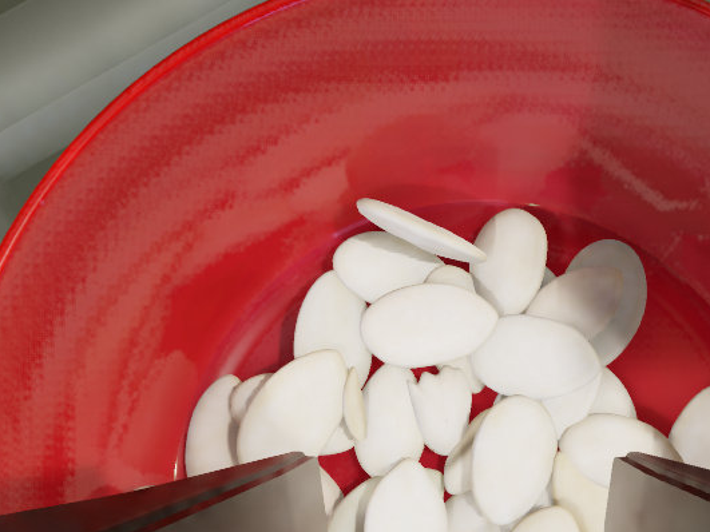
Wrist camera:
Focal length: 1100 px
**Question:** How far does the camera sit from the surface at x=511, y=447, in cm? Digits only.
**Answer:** 15.8

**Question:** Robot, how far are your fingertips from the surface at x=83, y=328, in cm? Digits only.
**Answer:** 5.7

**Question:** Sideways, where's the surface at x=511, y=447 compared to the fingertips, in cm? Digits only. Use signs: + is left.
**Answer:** -0.7

